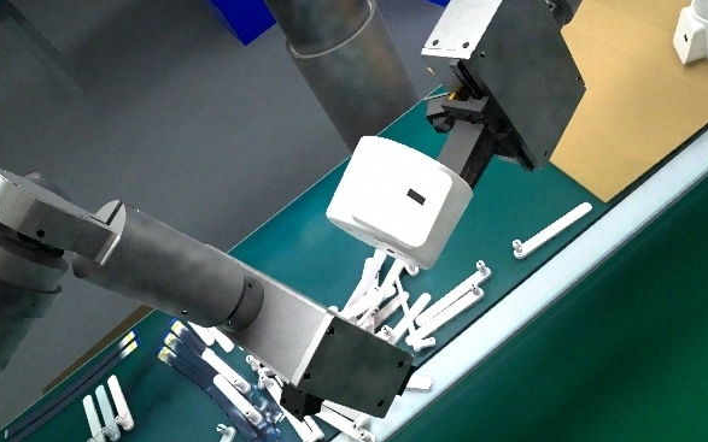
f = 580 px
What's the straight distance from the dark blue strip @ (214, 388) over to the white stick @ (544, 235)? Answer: Looks like 450 mm.
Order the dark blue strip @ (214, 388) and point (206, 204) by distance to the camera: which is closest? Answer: The dark blue strip @ (214, 388) is the nearer one.
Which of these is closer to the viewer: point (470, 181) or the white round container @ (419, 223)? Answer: The white round container @ (419, 223).
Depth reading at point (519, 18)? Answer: Approximately 407 mm.
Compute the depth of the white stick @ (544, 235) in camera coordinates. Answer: 673 mm or so.
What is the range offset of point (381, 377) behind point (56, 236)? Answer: Roughly 92 mm farther from the camera.
